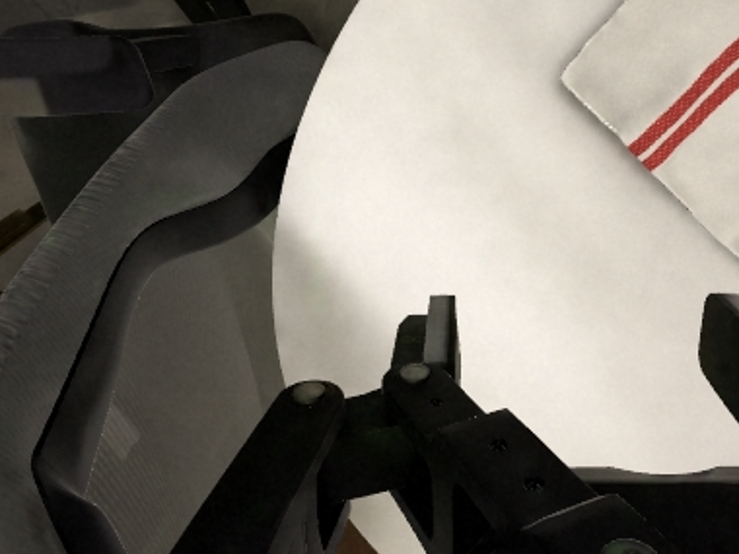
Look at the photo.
The surface at column 362, row 269 sits 19.7 inches from the camera.
In the comparison between the surface at column 18, row 61 and the surface at column 115, row 199, the closer to the camera is the surface at column 115, row 199.
The surface at column 623, row 483 lies at a distance from the surface at column 362, row 269 of about 16.3 inches.
Relative to the camera, the surface at column 154, row 65 sits at a depth of 26.7 inches.
The surface at column 615, row 129 lies at roughly 15.4 inches from the camera.
In this image, the depth of the surface at column 263, row 483 is roughly 3.7 inches.
The surface at column 263, row 483 and the surface at column 18, row 61 are 25.3 inches apart.
Looking through the camera, the surface at column 623, row 483 is about 3.5 inches away.
